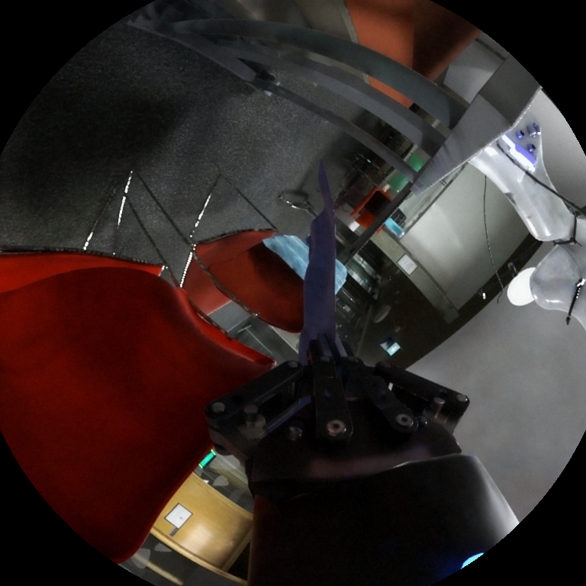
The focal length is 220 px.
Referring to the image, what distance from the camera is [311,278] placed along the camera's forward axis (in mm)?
254

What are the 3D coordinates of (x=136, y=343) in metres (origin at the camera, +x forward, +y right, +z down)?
(0.212, -0.184, 0.060)

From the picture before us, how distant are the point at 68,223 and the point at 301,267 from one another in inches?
31.14

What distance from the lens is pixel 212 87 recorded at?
49.7 cm

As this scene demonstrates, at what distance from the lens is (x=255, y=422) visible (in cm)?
7.9

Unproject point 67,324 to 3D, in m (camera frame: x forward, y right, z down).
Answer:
(0.150, -0.243, 0.034)

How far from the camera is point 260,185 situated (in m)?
1.294

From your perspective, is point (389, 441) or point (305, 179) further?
point (305, 179)

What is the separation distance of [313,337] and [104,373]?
22.3 centimetres

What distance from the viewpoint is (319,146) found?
4.631 feet

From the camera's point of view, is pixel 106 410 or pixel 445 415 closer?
pixel 445 415

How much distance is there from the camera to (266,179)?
1.295 meters

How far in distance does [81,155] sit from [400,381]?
0.821 metres

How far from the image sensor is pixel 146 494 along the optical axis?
0.084 metres

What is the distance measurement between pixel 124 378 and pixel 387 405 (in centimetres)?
22.7

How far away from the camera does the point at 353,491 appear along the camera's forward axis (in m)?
0.030

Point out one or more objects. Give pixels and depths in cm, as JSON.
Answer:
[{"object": "dark red chair", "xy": [239, 262], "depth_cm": 56.6}, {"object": "blue cloth", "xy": [318, 291], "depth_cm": 23.4}]

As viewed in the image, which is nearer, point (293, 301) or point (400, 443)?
point (400, 443)
